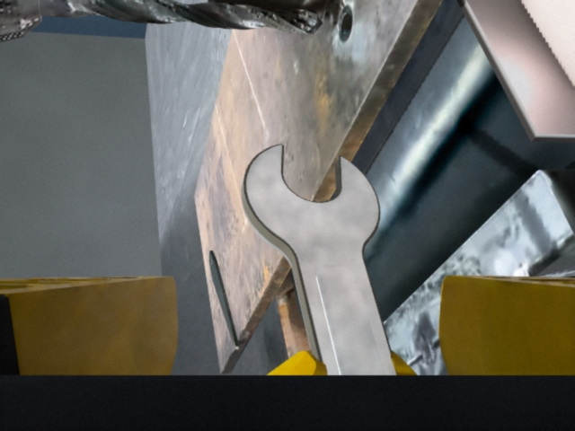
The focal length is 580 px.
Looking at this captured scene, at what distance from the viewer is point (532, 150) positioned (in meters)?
0.268

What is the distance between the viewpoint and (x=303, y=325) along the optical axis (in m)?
0.502

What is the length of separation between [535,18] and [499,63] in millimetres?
42

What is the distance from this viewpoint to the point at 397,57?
11.10 inches

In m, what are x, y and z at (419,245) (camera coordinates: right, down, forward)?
(0.079, 0.018, 0.350)

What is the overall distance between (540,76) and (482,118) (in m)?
0.035

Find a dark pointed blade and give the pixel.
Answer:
[213,269]

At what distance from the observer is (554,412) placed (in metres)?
0.025

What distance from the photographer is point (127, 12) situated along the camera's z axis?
0.921ft

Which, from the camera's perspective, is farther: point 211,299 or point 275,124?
point 211,299

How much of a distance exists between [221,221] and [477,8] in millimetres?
420

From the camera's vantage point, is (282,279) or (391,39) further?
(282,279)

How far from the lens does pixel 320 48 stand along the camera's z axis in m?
0.359

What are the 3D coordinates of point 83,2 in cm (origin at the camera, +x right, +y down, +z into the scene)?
(-9.5, -10.0, 27.3)

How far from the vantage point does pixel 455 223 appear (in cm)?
32.2

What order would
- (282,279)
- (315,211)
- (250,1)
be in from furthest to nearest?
(282,279) > (250,1) > (315,211)

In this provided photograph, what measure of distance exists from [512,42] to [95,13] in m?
0.192

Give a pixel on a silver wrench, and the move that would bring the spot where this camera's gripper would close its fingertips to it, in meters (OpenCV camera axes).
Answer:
[327, 246], offset (0.010, -0.007, 0.090)

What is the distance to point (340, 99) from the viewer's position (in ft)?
1.092
